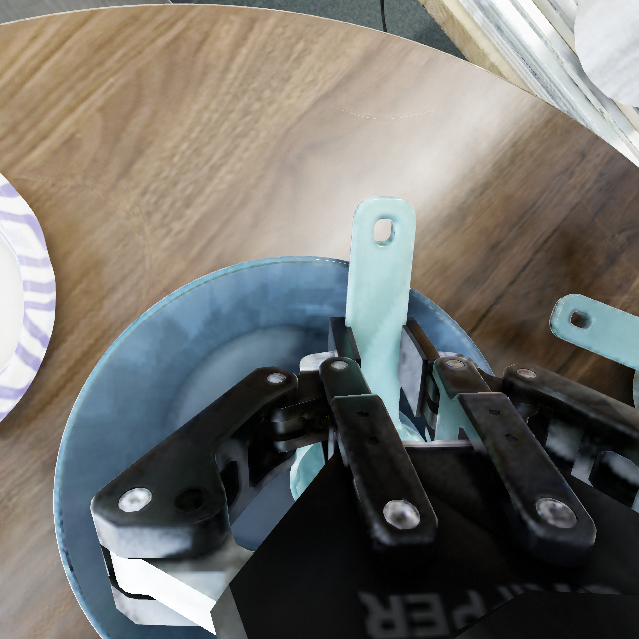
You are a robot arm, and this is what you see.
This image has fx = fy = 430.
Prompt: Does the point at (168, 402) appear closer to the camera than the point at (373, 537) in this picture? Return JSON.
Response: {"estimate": false}

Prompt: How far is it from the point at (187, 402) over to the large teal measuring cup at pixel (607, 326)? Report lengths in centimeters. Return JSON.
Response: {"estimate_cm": 20.2}

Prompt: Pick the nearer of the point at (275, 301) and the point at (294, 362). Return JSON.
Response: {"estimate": "point at (275, 301)"}

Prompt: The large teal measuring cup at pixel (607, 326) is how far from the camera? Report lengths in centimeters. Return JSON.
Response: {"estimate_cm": 19.4}

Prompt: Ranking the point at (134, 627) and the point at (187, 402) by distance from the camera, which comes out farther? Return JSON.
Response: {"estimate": "point at (187, 402)"}

